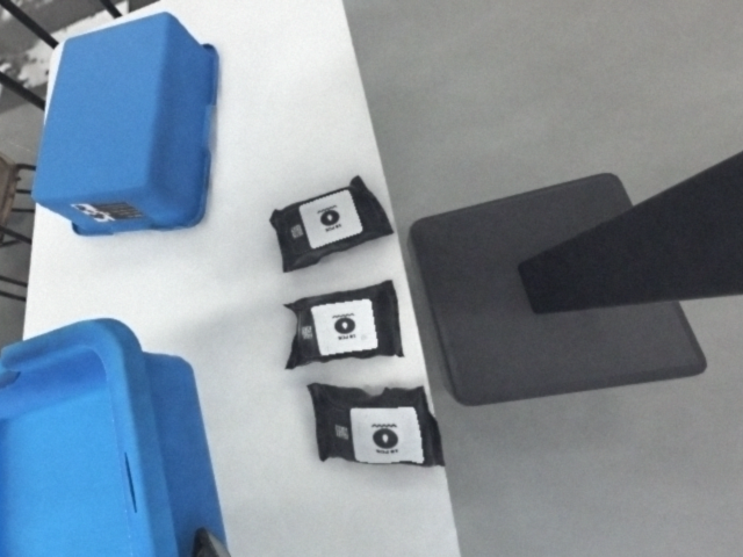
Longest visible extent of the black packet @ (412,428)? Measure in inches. around 4.9 inches
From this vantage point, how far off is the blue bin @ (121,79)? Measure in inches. around 14.4 inches
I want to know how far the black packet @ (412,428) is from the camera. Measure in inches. around 9.9 inches
